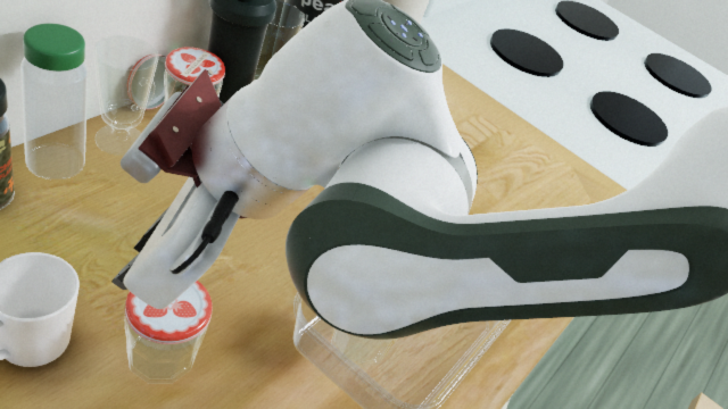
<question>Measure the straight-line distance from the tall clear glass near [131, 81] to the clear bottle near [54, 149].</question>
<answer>12.3 cm.</answer>
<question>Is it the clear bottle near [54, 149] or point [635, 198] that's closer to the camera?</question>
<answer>Point [635, 198].</answer>
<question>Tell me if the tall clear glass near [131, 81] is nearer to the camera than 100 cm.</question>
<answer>Yep.</answer>
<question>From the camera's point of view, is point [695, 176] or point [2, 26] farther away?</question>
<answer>Point [2, 26].</answer>
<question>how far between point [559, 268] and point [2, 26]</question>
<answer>68.2 cm.</answer>
